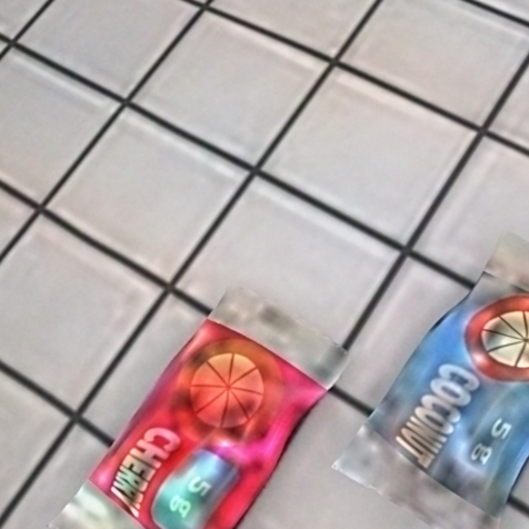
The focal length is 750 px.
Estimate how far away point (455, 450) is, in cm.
16.2
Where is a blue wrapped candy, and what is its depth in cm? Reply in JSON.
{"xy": [458, 409], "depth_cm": 16.4}
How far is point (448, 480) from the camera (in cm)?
16.1
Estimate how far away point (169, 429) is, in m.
0.170
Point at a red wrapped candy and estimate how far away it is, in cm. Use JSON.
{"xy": [257, 375], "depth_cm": 17.4}
